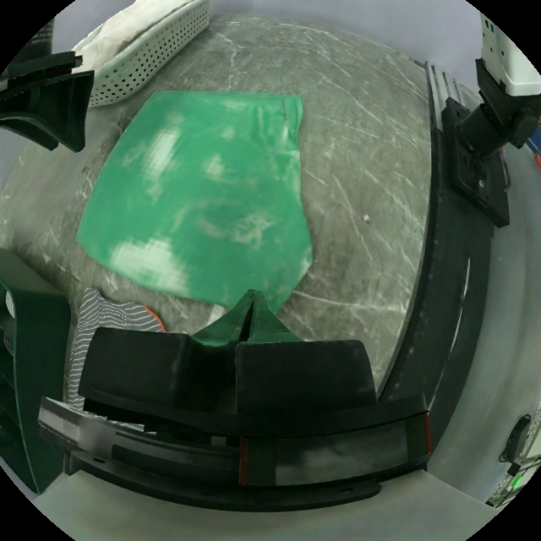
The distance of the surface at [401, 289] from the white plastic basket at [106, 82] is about 0.437 m.
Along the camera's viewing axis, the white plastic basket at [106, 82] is 0.173 m out.
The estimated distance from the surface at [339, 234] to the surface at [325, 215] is 0.023 m.
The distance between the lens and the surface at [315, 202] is 0.213 m.
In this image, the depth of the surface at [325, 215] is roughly 0.211 m.
